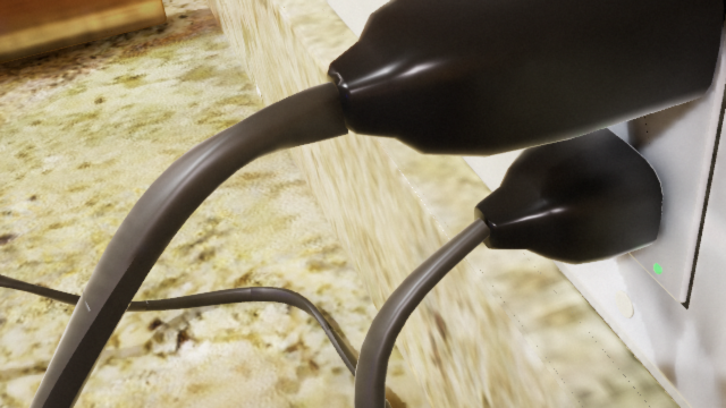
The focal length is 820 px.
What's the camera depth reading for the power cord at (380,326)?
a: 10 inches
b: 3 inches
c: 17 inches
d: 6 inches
d
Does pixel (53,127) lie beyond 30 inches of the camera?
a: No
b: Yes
a
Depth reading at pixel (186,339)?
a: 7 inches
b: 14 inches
b
